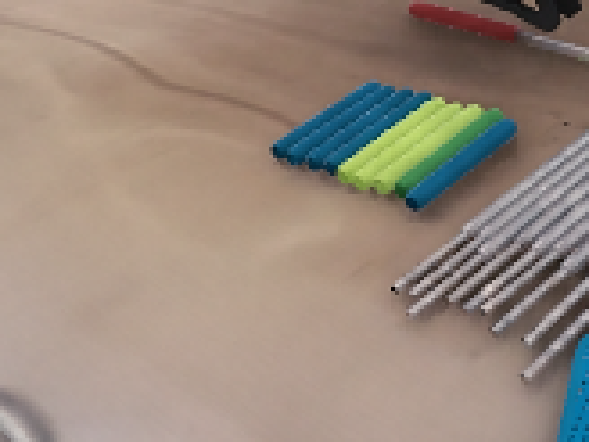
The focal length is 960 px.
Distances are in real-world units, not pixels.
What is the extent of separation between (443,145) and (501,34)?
0.527ft

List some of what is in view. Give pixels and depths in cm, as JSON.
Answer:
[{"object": "yellow-green grip", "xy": [364, 177], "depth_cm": 59.9}]

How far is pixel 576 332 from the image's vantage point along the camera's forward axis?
482 millimetres

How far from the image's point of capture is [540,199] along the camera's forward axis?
1.838 ft

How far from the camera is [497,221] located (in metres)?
0.55

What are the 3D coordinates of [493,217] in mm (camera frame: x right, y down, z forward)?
(116, -4, 558)

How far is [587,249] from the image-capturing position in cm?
52.2

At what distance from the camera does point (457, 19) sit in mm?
748

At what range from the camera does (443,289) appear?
0.52 meters

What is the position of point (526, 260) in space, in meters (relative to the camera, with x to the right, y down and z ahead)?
(0.126, 0.020, 0.526)

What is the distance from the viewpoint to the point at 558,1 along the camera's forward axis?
2.271ft

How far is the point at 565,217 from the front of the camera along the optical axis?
21.45 inches
